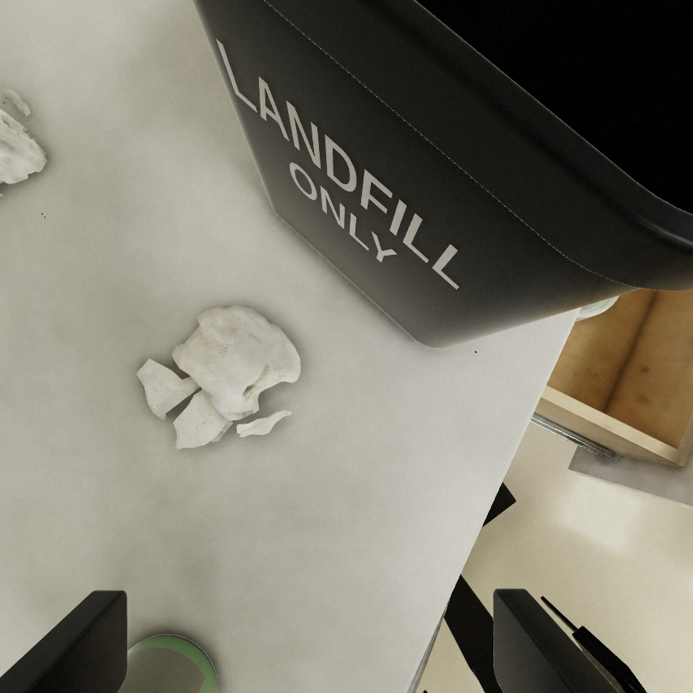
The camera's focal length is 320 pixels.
Who's farther from the camera here, the spot at pixel <489, 663> or the spot at pixel <368, 506>? Probably the spot at pixel <489, 663>.
Which object, the spot at pixel <451, 315> or the white scraps at pixel <248, 355>, has more distance to the camera? The white scraps at pixel <248, 355> is the more distant one.
Estimate how far the spot at pixel <510, 411> lies from the white scraps at pixel <248, 355> in the physical scene. Measure in inches. I'd say 6.7 inches.
How far is it from the spot at pixel <368, 506> over to the spot at pixel <451, 315> in inches? About 5.3 inches apart.
In three-dimensional space, how far apart are the spot at pixel <218, 681> and the spot at pixel <478, 483> in inches? About 8.0 inches.
